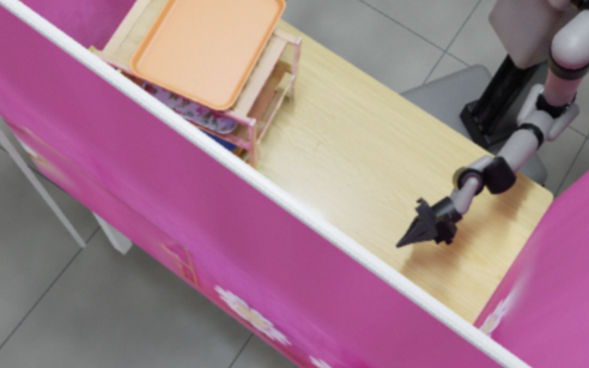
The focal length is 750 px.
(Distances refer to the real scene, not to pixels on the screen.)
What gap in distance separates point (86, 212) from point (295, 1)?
1.070 m

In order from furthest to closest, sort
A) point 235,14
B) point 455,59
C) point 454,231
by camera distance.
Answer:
point 455,59
point 235,14
point 454,231

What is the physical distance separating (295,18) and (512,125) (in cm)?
91.2

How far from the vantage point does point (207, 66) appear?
1505 mm

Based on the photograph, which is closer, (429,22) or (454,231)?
(454,231)

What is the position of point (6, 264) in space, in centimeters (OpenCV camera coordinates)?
(-89.2, 24.8, 239.6)

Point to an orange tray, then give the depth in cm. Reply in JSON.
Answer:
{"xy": [200, 38], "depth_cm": 152.5}

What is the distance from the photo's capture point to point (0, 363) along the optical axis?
7.526 feet

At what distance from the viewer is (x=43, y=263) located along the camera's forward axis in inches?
94.61

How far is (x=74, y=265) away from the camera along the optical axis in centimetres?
240.5

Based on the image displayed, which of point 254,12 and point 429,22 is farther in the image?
point 429,22

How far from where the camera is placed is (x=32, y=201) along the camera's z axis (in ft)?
8.100

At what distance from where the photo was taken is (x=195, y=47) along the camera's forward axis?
1518 mm

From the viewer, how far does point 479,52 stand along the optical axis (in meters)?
2.758

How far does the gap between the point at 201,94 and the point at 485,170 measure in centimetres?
58.9

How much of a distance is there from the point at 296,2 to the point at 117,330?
1.320m

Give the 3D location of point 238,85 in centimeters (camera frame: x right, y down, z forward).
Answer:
(-11.0, -19.5, 149.2)

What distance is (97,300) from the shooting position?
2.372 metres
